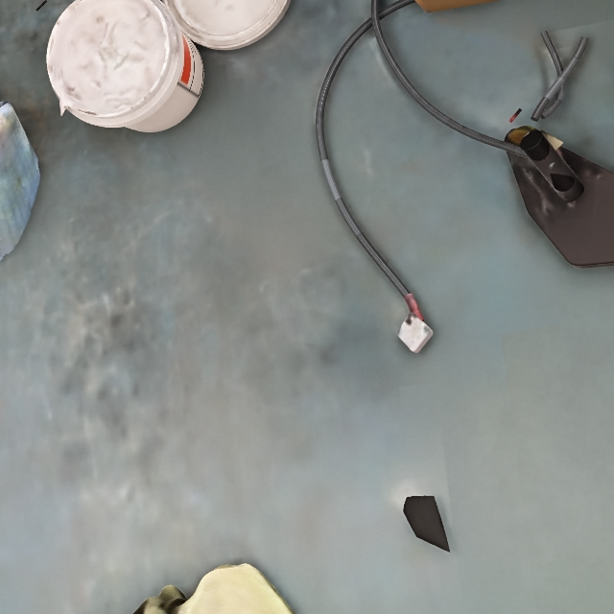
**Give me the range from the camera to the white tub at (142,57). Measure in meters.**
1.90 metres

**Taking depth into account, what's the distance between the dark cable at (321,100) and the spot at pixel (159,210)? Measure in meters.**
0.18 metres

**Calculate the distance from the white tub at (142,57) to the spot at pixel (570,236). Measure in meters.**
0.41 metres

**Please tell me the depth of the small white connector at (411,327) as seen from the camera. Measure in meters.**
1.86 metres

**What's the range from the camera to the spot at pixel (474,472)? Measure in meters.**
1.84 metres

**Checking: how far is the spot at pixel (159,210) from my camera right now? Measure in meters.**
1.97 metres

